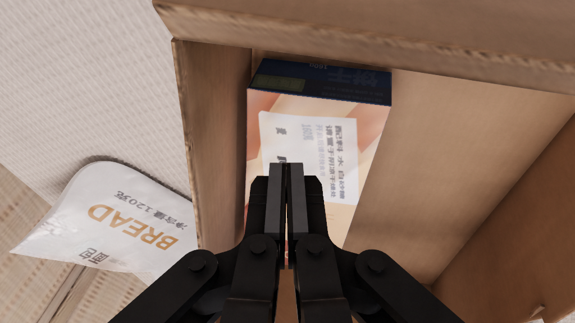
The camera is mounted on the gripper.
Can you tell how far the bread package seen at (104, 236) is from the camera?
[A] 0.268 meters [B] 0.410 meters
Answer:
B
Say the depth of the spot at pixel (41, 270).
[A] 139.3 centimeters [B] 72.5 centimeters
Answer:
B
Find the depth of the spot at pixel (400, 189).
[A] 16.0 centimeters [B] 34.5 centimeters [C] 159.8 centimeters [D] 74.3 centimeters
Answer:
B
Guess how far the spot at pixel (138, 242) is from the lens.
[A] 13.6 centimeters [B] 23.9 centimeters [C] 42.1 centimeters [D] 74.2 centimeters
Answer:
C
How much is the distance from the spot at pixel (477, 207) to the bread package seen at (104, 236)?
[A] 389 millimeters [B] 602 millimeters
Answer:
A
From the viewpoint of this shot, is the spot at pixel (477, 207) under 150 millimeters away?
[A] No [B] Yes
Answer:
A
